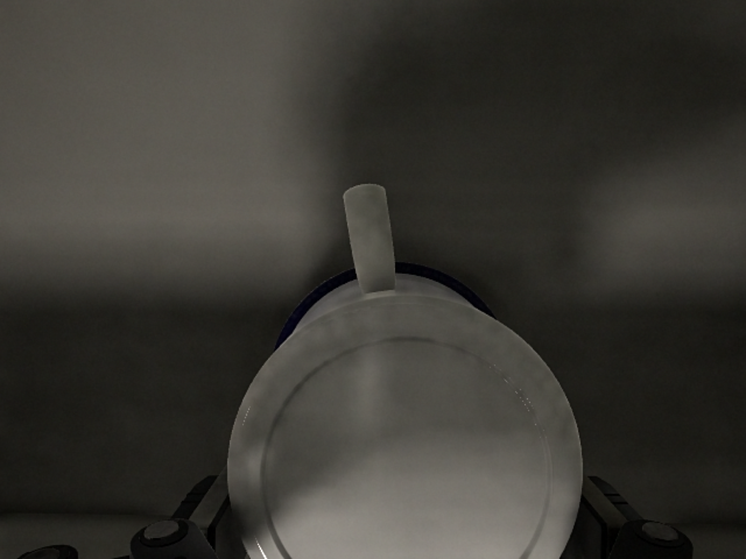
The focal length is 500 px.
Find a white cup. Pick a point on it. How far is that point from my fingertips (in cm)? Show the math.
Where the fingertips would meet: pixel (397, 474), depth ≈ 14.8 cm
White cup: pixel (461, 420), depth ≈ 10.9 cm
Forward = object depth - fingertip depth = 10.9 - 14.8 = -3.9 cm
Right of the fingertips ≈ 1.2 cm
Down from the fingertips ≈ -2.7 cm
Total distance = √(forward² + right² + down²) = √((-3.9)² + 1.2² + (-2.7)²) = 4.9 cm
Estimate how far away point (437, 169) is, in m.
0.203
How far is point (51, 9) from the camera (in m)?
0.203
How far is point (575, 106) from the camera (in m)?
0.200
